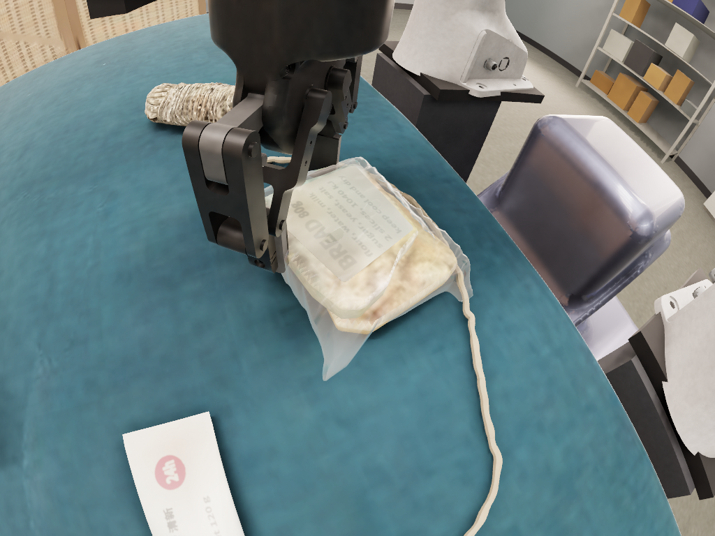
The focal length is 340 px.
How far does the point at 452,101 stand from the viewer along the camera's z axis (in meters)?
0.404

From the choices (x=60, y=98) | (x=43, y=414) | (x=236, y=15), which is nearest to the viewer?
(x=236, y=15)

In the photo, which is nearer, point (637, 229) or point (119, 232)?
point (119, 232)

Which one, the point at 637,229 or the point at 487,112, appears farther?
the point at 487,112

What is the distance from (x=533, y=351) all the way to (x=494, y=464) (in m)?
0.080

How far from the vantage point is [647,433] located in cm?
18.9

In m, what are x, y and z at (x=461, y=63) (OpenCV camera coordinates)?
(0.127, -0.252, 0.359)

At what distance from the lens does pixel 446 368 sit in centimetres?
18.9

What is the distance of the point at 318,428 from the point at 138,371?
0.351 ft

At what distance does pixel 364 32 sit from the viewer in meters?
0.100

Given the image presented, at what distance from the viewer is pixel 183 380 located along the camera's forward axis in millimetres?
165

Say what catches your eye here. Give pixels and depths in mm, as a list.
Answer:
- white toothpaste tube [172, 500]: 118 mm
- rope cord [473, 336]: 197 mm

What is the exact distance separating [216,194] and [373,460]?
0.143 m

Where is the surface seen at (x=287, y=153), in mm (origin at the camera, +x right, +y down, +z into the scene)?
(-32, -52, 148)

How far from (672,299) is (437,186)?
25.1cm

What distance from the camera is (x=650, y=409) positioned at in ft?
0.616

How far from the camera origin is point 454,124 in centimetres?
44.0

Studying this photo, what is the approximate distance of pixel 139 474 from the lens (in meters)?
0.124
